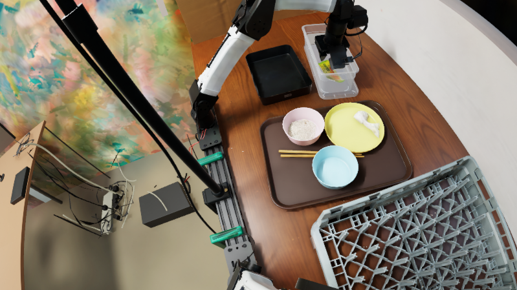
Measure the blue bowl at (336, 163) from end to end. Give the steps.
Real size ≈ 11.7 cm
Edge pixels: (315, 176), (355, 156)
Size in pixels = √((355 - 315)² + (176 - 156)²) = 45 px
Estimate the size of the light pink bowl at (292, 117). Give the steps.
Real size ≈ 11.9 cm
Edge pixels: (282, 126), (324, 126)
Size in pixels = 324 - 282 = 42 px
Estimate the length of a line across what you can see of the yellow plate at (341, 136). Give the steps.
Real size ≈ 18.5 cm
Edge pixels: (326, 114), (382, 140)
Size in pixels = √((382 - 326)² + (140 - 114)²) = 62 px
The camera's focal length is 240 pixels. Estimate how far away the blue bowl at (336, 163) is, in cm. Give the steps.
Depth = focal length × real size / size in pixels = 240 × 11.7 / 45 = 62.4 cm
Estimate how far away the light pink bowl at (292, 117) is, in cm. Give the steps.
Depth = focal length × real size / size in pixels = 240 × 11.9 / 42 = 68.0 cm
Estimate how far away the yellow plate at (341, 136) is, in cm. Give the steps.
Depth = focal length × real size / size in pixels = 240 × 18.5 / 62 = 71.6 cm
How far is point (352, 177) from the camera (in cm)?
60.7
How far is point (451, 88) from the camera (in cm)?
60.6
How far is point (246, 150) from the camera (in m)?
0.720
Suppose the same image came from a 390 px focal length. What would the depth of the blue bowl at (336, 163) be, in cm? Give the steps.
Depth = focal length × real size / size in pixels = 390 × 11.7 / 45 = 101.4 cm
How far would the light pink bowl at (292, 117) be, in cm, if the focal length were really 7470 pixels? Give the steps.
Depth = focal length × real size / size in pixels = 7470 × 11.9 / 42 = 2116.5 cm
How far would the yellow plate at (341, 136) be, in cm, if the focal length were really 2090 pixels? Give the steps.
Depth = focal length × real size / size in pixels = 2090 × 18.5 / 62 = 623.6 cm
